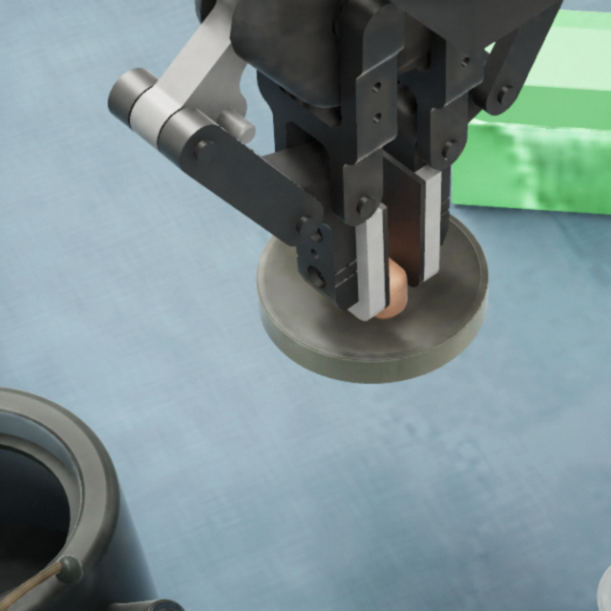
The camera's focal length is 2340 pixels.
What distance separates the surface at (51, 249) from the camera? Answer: 72.7 cm
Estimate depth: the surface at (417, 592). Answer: 63.5 cm
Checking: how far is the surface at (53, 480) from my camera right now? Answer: 61.5 cm
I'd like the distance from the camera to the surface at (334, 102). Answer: 50.8 cm
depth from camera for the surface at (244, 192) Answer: 50.1 cm
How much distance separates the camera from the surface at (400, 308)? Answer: 57.8 cm
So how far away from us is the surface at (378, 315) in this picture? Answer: 57.8 cm
